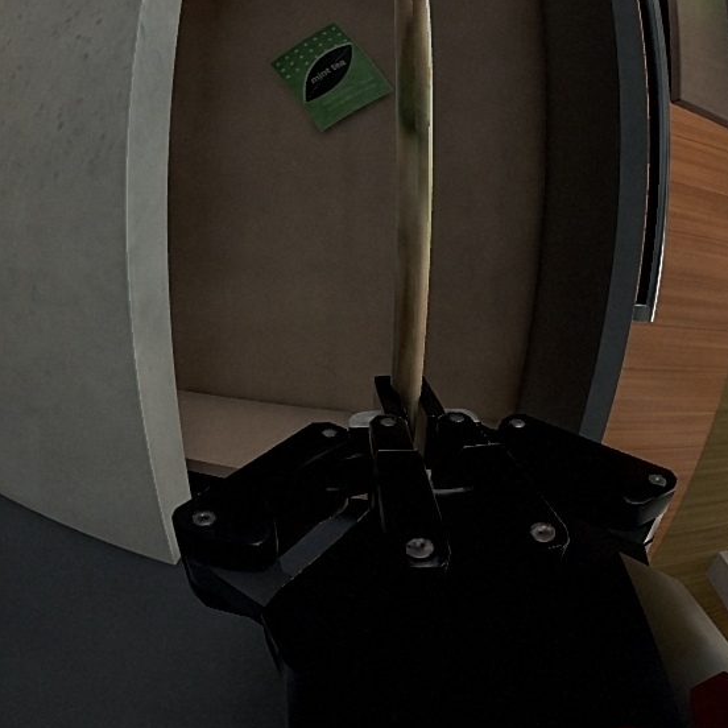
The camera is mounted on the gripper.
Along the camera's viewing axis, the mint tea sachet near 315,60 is 0.289 m out.
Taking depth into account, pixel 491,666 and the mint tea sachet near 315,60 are 0.384 m apart.
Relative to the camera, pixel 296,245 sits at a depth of 0.351 m.
